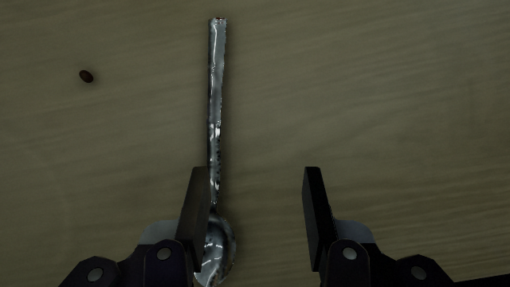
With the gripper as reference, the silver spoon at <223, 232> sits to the left.
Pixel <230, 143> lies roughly 6.2 centimetres from the fingertips.
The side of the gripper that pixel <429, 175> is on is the right.
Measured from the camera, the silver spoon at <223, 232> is 19.8 centimetres away.
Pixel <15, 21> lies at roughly 17.5 centimetres from the camera.
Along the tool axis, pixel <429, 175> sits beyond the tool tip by 4.6 centimetres.
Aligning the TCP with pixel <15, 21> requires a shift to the left.
